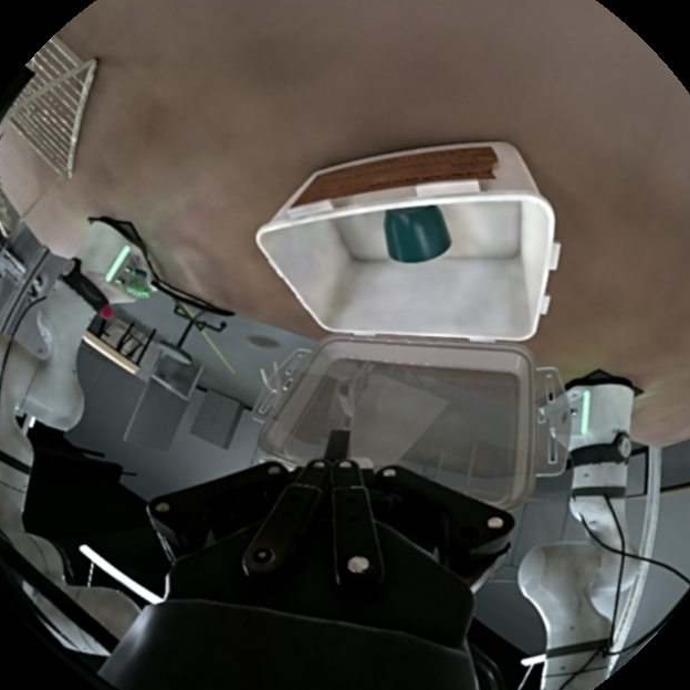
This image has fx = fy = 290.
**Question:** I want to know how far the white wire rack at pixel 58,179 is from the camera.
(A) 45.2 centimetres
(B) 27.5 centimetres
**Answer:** B

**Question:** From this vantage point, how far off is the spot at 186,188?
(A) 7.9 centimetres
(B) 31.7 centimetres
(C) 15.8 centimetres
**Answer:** B

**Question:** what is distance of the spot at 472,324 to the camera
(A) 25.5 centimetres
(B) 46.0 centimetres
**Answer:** A

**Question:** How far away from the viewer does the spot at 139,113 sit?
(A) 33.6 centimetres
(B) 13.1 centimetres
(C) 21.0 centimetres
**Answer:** C

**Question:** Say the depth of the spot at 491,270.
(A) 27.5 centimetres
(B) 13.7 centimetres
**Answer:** A

